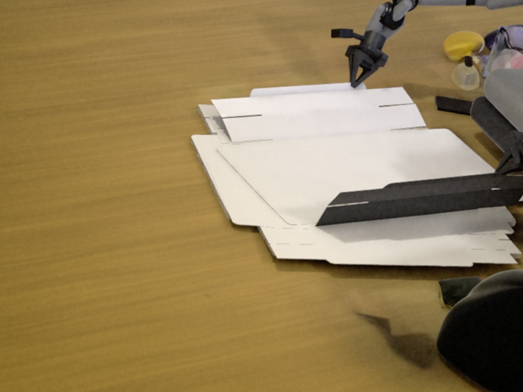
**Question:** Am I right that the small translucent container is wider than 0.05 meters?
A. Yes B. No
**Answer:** A

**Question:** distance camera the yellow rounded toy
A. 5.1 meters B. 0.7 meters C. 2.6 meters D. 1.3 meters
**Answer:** A

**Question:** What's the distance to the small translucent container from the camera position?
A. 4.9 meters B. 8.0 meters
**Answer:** A

